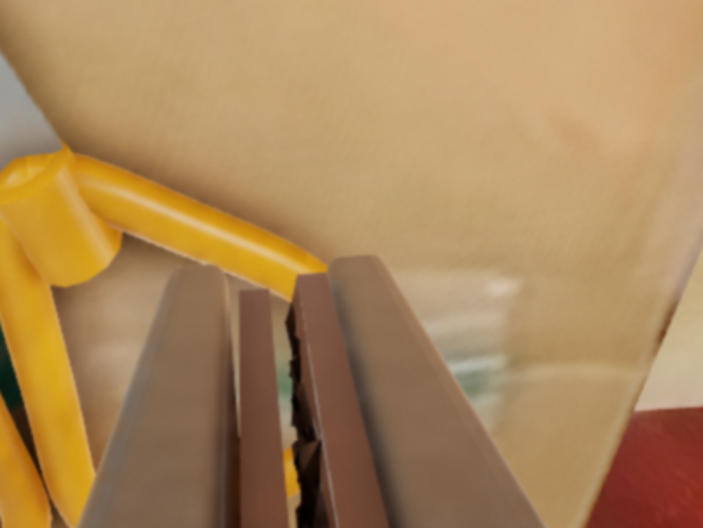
[request] Say the depth of the spot at (399, 37). Measure in centimeters.
[reply] about 15.6 cm
[request] Which is farther away in this picture, the spot at (306, 278) or the spot at (30, 364)?
[reply] the spot at (30, 364)
[request] Pick the farther one: the spot at (656, 235) or the spot at (359, 334).
[reply] the spot at (656, 235)
